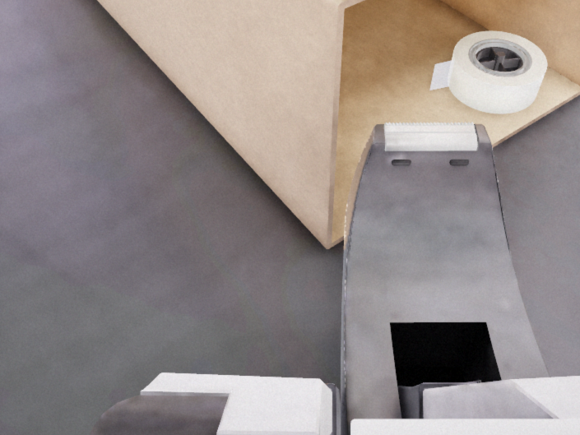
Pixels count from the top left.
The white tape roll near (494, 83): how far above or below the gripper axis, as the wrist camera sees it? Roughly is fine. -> Up by 11cm.
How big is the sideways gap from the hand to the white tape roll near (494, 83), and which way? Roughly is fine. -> Right by 8cm.
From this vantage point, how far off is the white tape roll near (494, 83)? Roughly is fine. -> 29cm.
